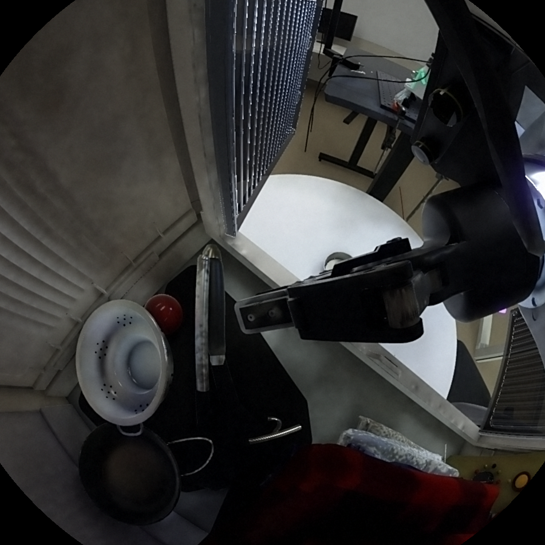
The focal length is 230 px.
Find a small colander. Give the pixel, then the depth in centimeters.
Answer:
(133,362), 18.5 centimeters

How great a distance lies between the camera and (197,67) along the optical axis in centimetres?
7.0

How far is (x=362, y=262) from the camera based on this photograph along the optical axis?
0.105 metres

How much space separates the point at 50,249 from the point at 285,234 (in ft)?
1.731

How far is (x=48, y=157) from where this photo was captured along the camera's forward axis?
0.065 m

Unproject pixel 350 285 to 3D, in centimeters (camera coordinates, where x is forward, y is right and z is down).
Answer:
(7.5, 2.6, 0.4)

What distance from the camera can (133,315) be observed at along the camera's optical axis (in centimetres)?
17.5

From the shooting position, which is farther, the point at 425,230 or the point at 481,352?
the point at 481,352

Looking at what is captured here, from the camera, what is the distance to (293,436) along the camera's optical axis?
0.596ft

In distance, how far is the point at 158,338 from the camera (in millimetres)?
145

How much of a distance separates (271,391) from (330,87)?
0.701 metres

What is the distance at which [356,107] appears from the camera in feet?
1.524

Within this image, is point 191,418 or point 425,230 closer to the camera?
point 425,230

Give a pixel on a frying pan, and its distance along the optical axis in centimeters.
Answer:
(147, 477), 11.2 centimeters

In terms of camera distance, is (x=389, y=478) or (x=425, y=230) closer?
(x=389, y=478)

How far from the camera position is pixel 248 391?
0.196m

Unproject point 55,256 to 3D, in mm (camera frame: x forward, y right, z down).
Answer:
(103, -143, -10)

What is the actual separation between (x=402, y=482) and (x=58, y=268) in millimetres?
237

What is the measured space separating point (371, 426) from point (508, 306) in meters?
0.147
